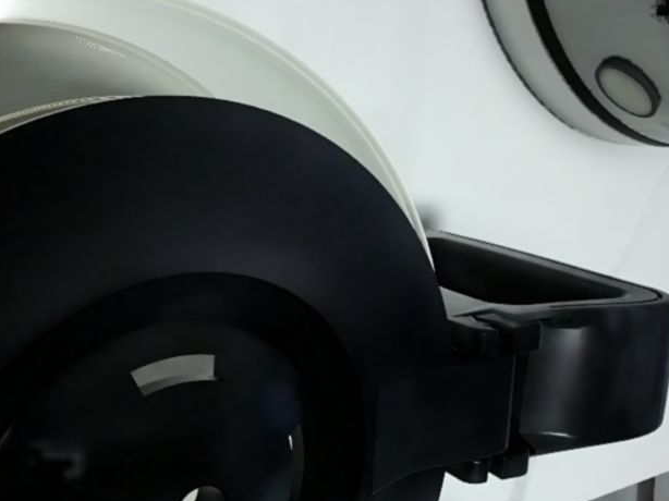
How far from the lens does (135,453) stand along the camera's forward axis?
8.4cm

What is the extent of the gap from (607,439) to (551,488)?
160 mm

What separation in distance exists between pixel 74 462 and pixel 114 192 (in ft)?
0.09

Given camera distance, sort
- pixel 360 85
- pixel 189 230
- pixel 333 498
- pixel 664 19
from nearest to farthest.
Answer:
pixel 189 230
pixel 333 498
pixel 664 19
pixel 360 85

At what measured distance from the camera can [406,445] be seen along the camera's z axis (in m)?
0.11

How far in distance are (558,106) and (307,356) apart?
171 millimetres

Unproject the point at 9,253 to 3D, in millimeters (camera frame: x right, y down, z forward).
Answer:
(-30, 0, 73)

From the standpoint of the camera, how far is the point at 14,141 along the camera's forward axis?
72mm

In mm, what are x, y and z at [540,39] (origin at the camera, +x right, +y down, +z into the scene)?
(59, -60, 224)

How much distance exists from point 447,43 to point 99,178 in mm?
171

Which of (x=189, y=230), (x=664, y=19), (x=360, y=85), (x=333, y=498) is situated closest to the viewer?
(x=189, y=230)

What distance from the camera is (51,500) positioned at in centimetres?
8.0

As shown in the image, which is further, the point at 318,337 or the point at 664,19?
the point at 664,19

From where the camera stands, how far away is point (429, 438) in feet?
0.38

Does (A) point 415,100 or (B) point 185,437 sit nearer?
(B) point 185,437

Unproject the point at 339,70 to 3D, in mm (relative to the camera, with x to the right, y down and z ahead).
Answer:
(1, -49, 215)

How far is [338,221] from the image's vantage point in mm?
100

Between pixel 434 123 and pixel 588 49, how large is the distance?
0.05 m

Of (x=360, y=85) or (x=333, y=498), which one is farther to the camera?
(x=360, y=85)

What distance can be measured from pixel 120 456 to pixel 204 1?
139 mm

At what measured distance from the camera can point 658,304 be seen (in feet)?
0.46

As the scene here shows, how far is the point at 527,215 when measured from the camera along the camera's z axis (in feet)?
0.84

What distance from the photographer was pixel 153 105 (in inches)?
3.17
